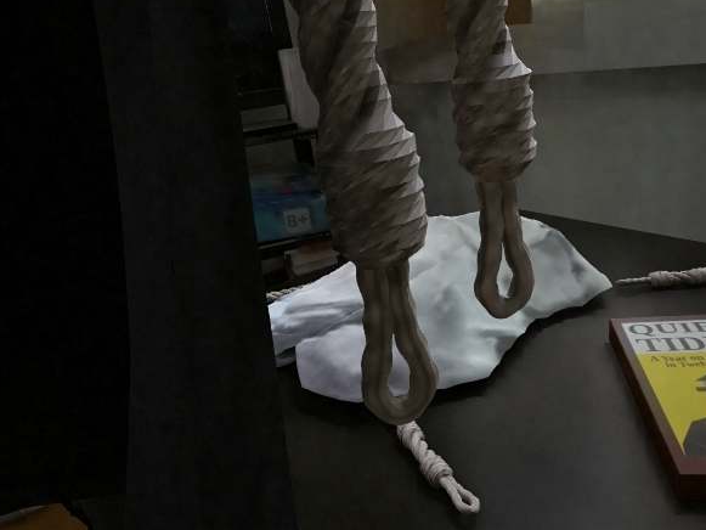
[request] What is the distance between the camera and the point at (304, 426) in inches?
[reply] about 16.6 inches
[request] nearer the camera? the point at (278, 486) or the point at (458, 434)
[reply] the point at (278, 486)
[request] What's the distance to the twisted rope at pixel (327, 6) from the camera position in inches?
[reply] about 2.9 inches
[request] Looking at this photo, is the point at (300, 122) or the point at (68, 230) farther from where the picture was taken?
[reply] the point at (300, 122)
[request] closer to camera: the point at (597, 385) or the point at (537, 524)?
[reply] the point at (537, 524)
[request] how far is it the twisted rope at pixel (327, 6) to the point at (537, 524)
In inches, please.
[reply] about 11.8 inches
